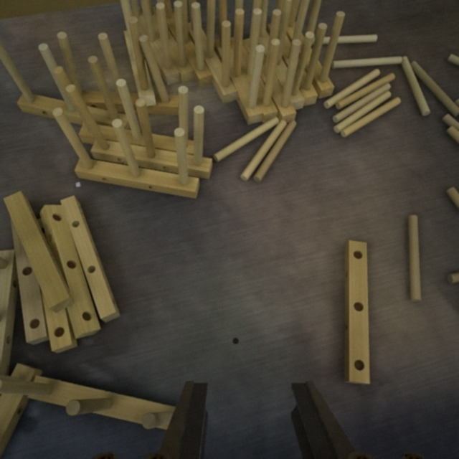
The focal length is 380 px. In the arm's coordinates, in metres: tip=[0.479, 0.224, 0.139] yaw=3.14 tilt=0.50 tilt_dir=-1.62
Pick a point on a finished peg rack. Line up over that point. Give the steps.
Finished peg rack: pixel (159, 162)
Going straight down, the gripper lands at: (237, 399)
Offset right in the picture ≈ -0.085 m
Offset up in the picture ≈ 0.240 m
Picture right, in the arm's axes = (cos(yaw), sin(yaw)) = (cos(3.14), sin(3.14)) = (-1.000, 0.002)
Picture up, in the arm's axes = (-sin(yaw), cos(yaw)) = (-0.002, -1.000)
Move = offset right × picture right + offset up × picture up = -0.085 × (-1.000, 0.002) + 0.240 × (-0.002, -1.000) = (0.085, -0.240) m
New position = tip + move = (0.479, 0.224) + (0.085, -0.240) = (0.564, -0.016) m
Length of the move = √(0.085² + (-0.240)²) = 0.255 m
Lined up to begin with (within 0.02 m)? 0.255 ≥ 0.02, so no
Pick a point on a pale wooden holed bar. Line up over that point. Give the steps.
Pale wooden holed bar: pixel (359, 282)
Going straight down, the gripper lands at: (237, 399)
Offset right in the picture ≈ 0.120 m
Offset up in the picture ≈ 0.104 m
Picture right, in the arm's axes = (cos(yaw), sin(yaw)) = (cos(3.14), sin(3.14)) = (-1.000, 0.002)
Picture up, in the arm's axes = (-sin(yaw), cos(yaw)) = (-0.002, -1.000)
Move = offset right × picture right + offset up × picture up = 0.120 × (-1.000, 0.002) + 0.104 × (-0.002, -1.000) = (-0.120, -0.104) m
New position = tip + move = (0.479, 0.224) + (-0.120, -0.104) = (0.359, 0.120) m
Length of the move = √((-0.120)² + (-0.104)²) = 0.159 m
Lined up to begin with (within 0.02 m)? 0.159 ≥ 0.02, so no
